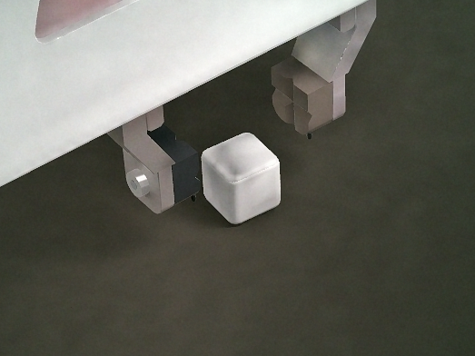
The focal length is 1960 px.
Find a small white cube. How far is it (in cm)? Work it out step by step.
Location: (232, 183)
Edge pixels: (225, 140), (257, 215)
Span in pixels = sqrt((257 - 225)^2 + (215 - 140)^2) = 82 px
Physical span: about 2.4 cm
Distance from the camera = focal length * physical span / span in pixels = 1960 * 2.4 / 82 = 57.4 cm
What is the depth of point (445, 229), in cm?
58.4
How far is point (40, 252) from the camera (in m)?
0.587
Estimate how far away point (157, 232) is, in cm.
59.1
